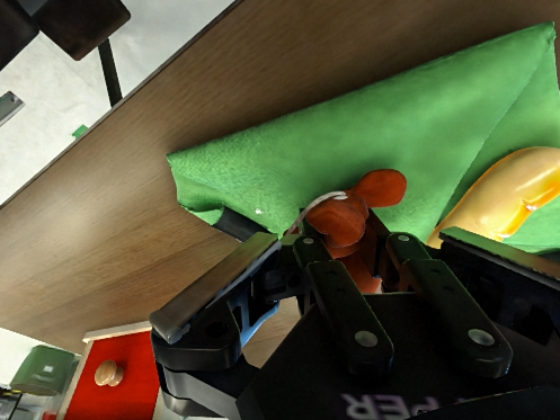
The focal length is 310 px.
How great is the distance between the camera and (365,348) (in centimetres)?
7.0

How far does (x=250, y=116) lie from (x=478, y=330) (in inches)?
5.15

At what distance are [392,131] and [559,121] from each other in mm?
80

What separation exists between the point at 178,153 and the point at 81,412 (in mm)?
305

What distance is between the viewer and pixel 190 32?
769 mm

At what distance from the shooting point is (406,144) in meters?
0.15

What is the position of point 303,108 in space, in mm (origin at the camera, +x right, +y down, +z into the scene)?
(11, -50, 154)

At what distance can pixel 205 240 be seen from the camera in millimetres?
237

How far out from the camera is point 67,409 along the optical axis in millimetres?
310

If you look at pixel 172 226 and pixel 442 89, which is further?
pixel 172 226

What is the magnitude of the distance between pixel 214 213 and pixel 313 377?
14.0 centimetres

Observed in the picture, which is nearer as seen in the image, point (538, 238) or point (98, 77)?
point (538, 238)

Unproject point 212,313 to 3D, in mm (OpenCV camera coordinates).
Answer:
(-19, 29, 86)

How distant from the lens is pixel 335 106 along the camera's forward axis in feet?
0.48

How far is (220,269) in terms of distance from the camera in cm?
10.0

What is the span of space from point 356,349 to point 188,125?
5.45 inches

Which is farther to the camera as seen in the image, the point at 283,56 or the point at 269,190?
the point at 269,190

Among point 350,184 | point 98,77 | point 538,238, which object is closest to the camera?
point 350,184

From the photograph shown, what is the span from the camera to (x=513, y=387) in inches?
2.72

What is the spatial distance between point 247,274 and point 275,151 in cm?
7.2

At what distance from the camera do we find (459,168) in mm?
169

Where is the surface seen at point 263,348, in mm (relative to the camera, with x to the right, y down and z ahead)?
(-23, 176, 398)

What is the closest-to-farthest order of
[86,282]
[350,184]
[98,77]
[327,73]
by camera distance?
[327,73]
[350,184]
[86,282]
[98,77]
